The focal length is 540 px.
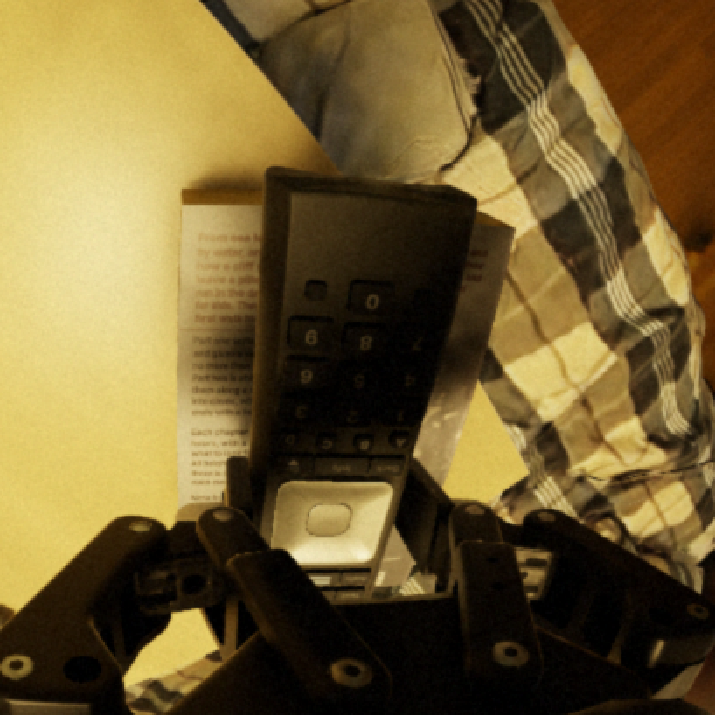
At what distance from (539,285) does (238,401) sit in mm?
599

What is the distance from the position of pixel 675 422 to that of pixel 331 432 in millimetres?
983

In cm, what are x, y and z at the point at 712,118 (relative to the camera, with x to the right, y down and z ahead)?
(117.0, -74.2, 135.2)

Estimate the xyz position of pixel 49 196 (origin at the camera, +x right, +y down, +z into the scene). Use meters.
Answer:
(-0.101, -0.056, 0.152)

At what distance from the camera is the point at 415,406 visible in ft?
0.444

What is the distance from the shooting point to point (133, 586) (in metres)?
0.099

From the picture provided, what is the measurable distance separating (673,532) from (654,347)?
567 mm

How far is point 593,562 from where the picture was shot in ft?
0.355

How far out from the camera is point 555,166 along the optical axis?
0.618 meters

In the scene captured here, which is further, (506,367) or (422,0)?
(506,367)

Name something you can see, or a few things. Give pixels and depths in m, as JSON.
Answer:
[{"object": "black remote control", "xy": [374, 366], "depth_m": 0.128}]

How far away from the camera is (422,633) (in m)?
0.084

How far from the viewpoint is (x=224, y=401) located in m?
0.171

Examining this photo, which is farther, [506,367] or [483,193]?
[506,367]

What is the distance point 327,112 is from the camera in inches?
19.78

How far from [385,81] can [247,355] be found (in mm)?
459

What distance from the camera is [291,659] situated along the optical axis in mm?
68

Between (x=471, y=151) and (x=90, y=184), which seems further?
(x=471, y=151)
